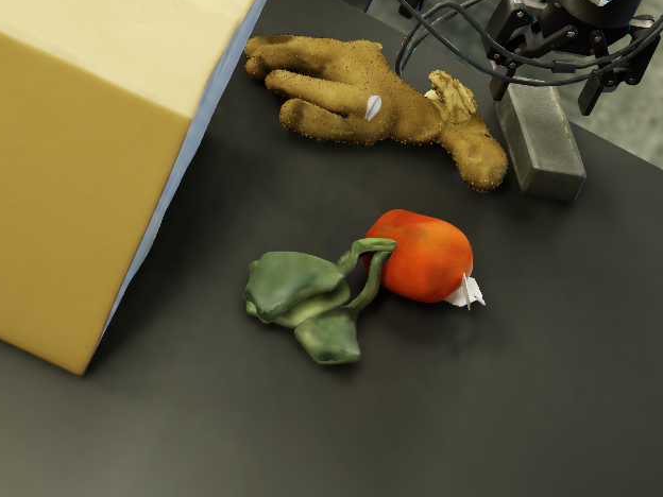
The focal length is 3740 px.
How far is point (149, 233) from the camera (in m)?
2.833
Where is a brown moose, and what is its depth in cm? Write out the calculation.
Pixel: (451, 119)
Edge pixels: (247, 60), (495, 138)
Size in pixels = sqrt((495 - 247)^2 + (138 - 60)^2) = 260 px
Physical size: about 21.8 cm
Depth = focal length * physical size / size in pixels = 3740 * 21.8 / 260 = 313.6 cm
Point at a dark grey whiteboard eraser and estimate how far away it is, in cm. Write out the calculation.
Pixel: (538, 160)
Edge pixels: (508, 152), (571, 132)
Size in pixels = sqrt((571 - 508)^2 + (152 - 132)^2) = 66 px
Physical size: about 5.7 cm
Depth = focal length * physical size / size in pixels = 3740 * 5.7 / 66 = 323.0 cm
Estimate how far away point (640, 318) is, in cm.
310.1
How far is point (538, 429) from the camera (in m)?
2.933
